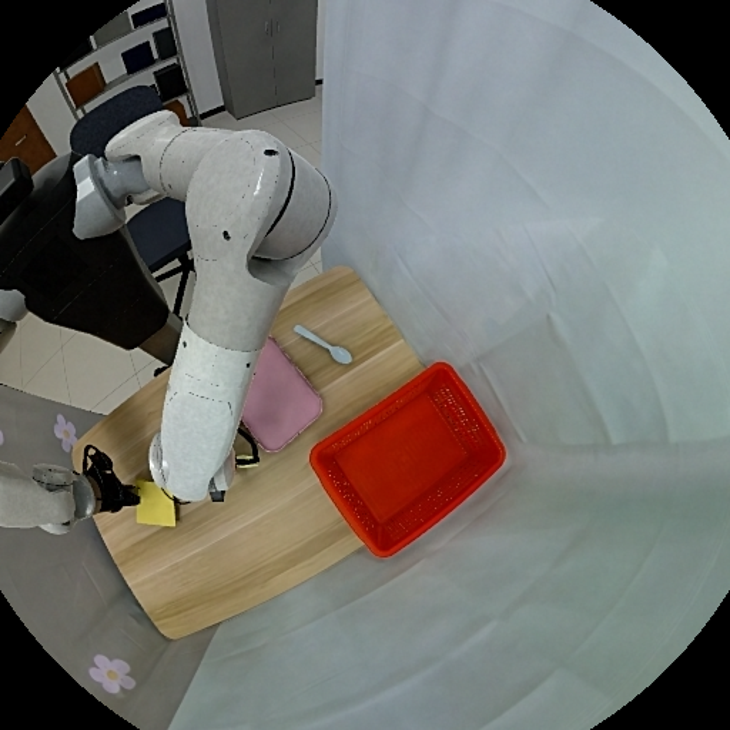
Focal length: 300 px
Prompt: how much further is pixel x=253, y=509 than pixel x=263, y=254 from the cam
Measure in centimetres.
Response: The gap is 33.5 cm.

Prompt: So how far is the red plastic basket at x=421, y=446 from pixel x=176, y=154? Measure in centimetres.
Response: That's roughly 66.5 cm.

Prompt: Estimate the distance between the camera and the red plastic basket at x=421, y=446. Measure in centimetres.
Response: Depth: 63.6 cm.

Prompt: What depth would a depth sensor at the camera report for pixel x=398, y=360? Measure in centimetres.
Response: That's 69.3 cm.

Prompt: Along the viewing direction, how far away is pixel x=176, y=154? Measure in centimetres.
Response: 19.6 cm, roughly.

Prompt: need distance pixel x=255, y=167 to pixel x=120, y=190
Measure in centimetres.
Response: Looks like 29.8 cm.

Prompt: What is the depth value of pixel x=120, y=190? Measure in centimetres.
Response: It's roughly 25.3 cm from the lens.

